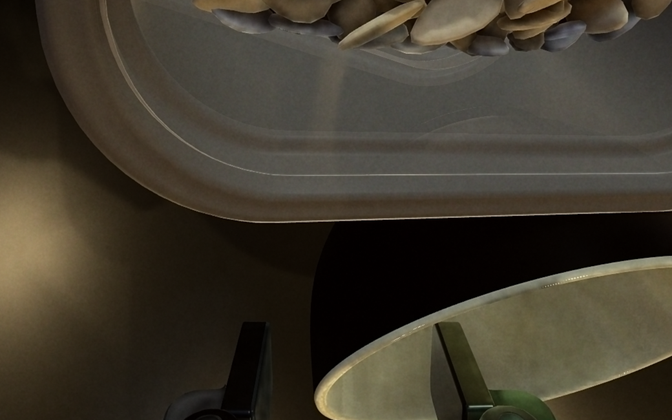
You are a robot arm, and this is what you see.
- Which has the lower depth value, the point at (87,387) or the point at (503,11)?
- the point at (503,11)
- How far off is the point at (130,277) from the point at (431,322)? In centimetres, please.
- 11.6 centimeters
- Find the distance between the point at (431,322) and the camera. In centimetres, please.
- 11.7 centimeters
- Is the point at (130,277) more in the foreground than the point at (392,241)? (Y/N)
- N
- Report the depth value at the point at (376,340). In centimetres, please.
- 12.3 centimeters
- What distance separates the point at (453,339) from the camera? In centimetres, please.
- 14.7 centimeters
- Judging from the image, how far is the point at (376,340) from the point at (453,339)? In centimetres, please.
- 3.1 centimeters
